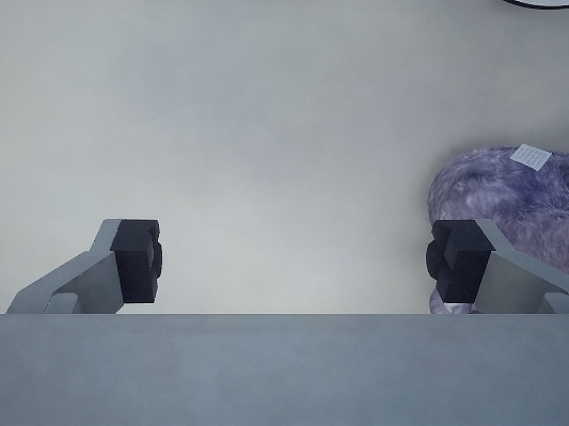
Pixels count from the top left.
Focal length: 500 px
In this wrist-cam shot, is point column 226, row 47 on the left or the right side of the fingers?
Left.
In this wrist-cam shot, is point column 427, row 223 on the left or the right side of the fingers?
Right.
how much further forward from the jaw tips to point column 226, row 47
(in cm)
27.9 cm.
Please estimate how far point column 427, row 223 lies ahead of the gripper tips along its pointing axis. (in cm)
28.4 cm.
